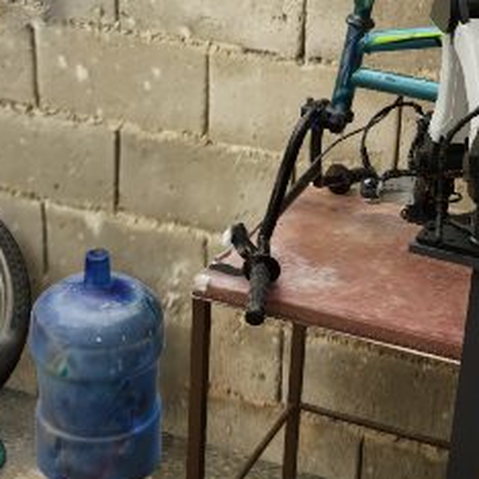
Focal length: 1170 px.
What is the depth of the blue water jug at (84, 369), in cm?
244.5
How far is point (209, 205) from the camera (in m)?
2.516
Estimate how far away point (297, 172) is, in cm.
240.8
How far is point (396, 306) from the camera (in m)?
1.804
